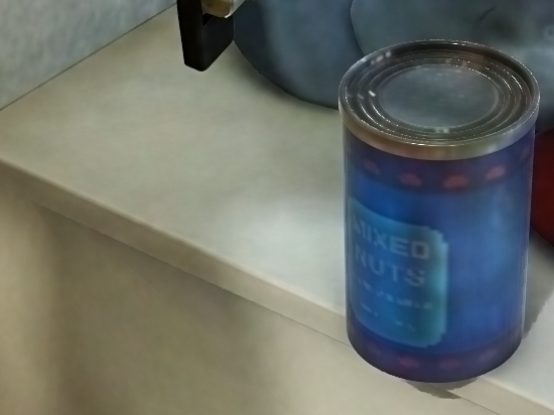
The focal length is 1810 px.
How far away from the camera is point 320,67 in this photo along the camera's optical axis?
0.890m

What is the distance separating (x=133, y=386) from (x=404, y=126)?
0.302m

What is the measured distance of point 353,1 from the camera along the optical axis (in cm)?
91.4

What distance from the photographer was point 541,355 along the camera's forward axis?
726 millimetres

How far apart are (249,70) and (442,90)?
0.248 m

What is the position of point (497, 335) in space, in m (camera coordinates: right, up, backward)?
(0.087, -0.051, -0.710)

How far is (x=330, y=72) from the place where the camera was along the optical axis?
88.8 cm

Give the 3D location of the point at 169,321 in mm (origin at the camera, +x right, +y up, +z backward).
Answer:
(-51, -55, -867)

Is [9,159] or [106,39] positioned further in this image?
[106,39]

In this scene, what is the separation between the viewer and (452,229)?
0.670m

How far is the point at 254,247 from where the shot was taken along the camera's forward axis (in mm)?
793

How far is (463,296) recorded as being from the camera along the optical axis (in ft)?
2.262

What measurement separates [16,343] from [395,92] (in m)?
0.357

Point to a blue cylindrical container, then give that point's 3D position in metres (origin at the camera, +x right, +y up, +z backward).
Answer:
(415,300), at (0.053, -0.036, -0.691)

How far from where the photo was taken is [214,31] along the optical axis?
2.005 feet

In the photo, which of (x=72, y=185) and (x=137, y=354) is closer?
(x=72, y=185)
